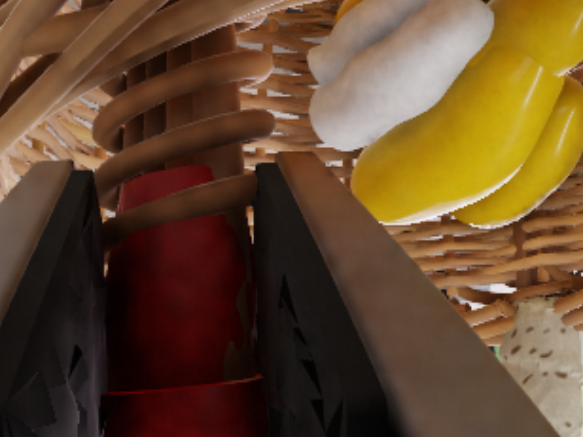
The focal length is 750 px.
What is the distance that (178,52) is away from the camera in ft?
0.26

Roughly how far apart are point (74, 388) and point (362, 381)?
0.03 metres

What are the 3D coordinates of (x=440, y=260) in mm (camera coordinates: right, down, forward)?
(46, 12, 231)

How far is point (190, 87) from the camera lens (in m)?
0.08

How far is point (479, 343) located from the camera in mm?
38

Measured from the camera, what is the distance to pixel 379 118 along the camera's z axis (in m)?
0.21

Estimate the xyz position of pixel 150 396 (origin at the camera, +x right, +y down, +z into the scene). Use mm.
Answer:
(-12, 15, 63)

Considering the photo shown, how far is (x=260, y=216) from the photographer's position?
0.218 feet

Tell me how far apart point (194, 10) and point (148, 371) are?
0.114 ft

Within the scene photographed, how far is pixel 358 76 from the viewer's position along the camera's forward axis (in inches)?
8.17

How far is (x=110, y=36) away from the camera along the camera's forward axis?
74 millimetres

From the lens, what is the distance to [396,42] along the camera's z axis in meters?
0.20

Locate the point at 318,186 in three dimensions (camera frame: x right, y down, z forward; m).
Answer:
(0.002, -0.003, 0.063)

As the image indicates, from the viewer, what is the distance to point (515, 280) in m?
0.22
